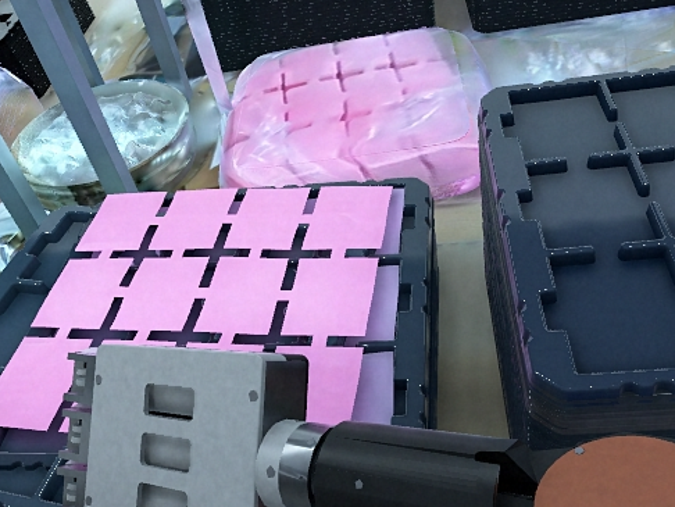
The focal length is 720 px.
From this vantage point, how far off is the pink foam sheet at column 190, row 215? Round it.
Roughly 76 centimetres.
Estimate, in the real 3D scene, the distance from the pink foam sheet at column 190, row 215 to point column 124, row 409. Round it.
Roughly 42 centimetres.
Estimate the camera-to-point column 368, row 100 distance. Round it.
Roughly 96 centimetres.
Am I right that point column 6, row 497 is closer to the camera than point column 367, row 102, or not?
Yes.
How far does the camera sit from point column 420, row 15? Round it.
Roughly 119 centimetres.
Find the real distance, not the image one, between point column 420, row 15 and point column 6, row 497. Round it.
Roughly 95 centimetres.
